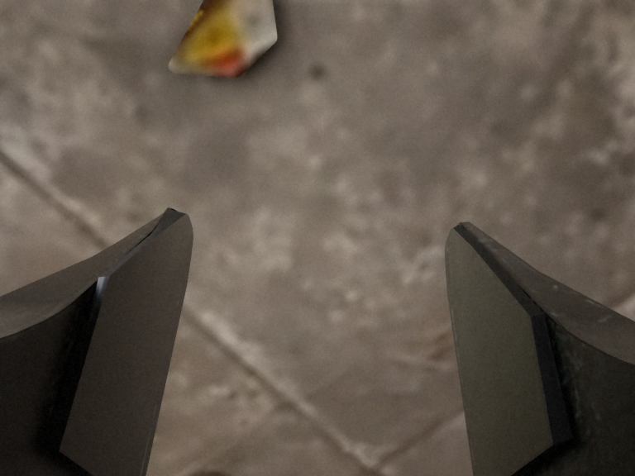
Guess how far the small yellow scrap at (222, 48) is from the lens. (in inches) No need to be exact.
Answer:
About 7 in from the camera.
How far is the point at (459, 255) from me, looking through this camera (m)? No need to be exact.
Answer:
0.14 m.
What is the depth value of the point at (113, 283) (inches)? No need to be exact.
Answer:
4 in or so.
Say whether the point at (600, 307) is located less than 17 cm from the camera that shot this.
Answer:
Yes
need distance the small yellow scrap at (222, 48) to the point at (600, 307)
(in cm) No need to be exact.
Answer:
Around 14 cm, point to point.
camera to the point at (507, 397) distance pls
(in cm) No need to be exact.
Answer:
That's 10 cm.
